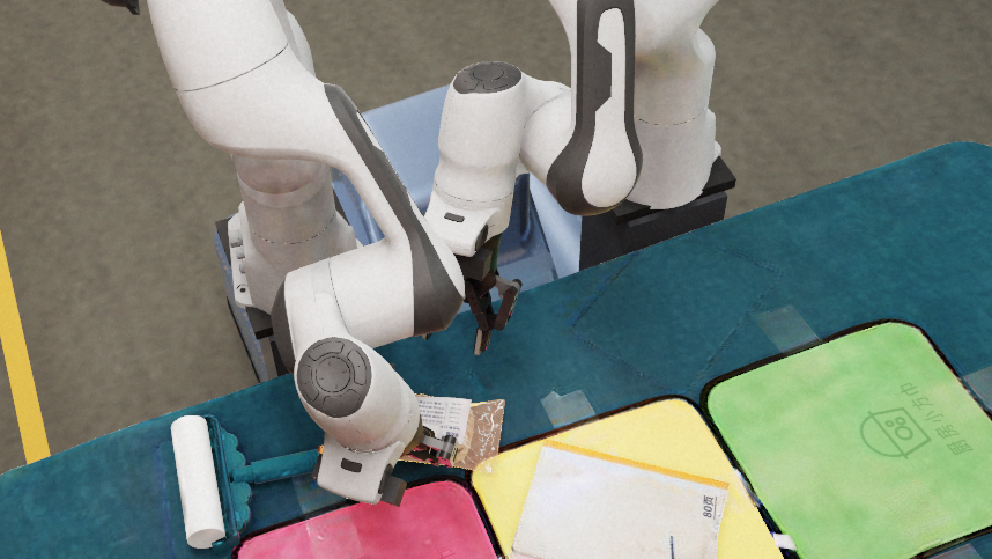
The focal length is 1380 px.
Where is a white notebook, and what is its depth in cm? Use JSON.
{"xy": [620, 535], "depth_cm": 153.1}
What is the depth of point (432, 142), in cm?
191.4
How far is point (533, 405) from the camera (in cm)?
166.2
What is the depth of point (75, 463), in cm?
168.8
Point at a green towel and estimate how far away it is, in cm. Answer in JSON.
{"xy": [875, 416], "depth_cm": 159.4}
